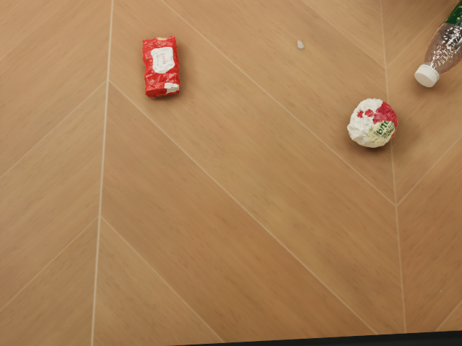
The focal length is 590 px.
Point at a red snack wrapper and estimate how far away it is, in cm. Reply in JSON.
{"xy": [159, 62], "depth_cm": 82.5}
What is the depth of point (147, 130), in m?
0.831
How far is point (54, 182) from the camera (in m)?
0.816
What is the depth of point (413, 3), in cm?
86.5
